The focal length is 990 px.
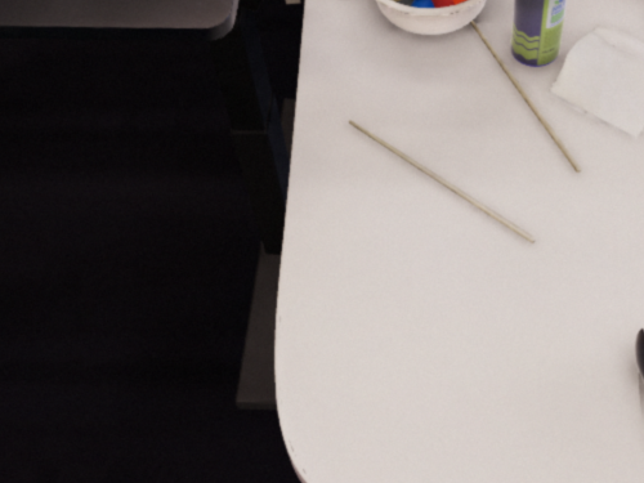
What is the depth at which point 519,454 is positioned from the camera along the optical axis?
0.76m

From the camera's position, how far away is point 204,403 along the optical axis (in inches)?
64.62

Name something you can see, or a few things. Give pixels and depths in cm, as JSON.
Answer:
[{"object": "white napkin", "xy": [625, 80], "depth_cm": 94.4}]

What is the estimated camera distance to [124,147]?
194.9 cm

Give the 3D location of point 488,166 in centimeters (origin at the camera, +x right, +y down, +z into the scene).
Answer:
(15.6, -7.0, 91.4)

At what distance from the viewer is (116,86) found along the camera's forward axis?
2037 mm

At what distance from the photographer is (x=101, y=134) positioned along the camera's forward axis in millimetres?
1973

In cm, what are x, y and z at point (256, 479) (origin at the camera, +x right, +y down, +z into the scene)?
(-9.7, 36.6, 156.2)

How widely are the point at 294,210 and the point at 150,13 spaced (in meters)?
0.21

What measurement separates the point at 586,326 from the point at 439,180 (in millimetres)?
192

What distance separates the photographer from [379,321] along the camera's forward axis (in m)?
0.84

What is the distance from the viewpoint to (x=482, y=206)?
2.904 feet

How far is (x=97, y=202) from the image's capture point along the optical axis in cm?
188.4
